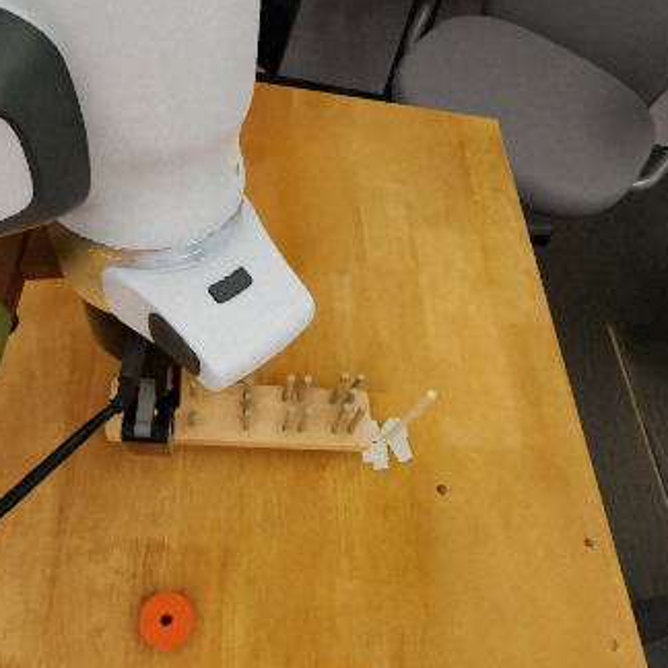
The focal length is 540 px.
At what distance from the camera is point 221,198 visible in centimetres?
22.4

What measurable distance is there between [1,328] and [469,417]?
0.39 meters

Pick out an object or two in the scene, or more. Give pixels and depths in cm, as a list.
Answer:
- wooden peg board (223,419): 41.5 cm

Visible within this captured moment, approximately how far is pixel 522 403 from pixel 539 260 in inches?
50.92

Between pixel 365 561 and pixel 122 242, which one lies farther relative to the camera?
pixel 365 561

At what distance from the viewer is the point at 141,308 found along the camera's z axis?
0.748 feet

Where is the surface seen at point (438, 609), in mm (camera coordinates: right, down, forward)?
(79, 214, 392)

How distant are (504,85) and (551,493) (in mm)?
909

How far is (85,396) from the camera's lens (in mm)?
423

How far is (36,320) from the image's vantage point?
1.484 feet

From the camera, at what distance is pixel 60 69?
152mm

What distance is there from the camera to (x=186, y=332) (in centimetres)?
22.1

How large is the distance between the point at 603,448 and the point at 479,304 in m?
1.00

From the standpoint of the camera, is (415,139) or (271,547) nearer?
(271,547)

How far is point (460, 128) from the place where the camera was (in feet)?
2.49

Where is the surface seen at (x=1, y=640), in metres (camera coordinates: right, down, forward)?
(-0.221, 0.202, 0.308)

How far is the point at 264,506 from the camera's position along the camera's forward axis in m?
0.41

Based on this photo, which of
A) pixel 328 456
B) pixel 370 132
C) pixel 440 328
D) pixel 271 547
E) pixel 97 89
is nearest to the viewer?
pixel 97 89
